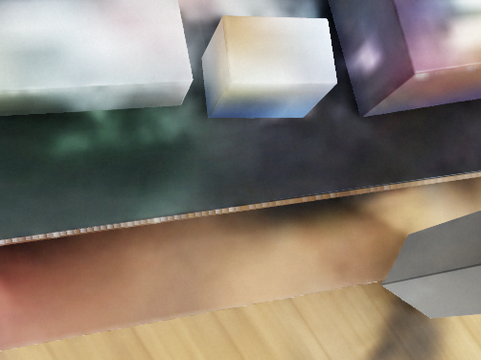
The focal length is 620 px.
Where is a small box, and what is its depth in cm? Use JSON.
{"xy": [269, 61], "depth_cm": 35.6}
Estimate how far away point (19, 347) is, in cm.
42.6
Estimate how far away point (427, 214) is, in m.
0.516
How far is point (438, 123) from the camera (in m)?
0.431
